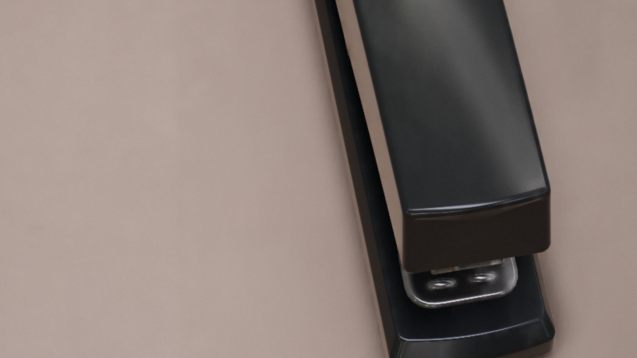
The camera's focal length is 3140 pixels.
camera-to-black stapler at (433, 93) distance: 57cm.
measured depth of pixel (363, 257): 61cm.
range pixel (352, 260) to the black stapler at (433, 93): 6cm.
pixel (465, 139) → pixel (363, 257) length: 6cm.
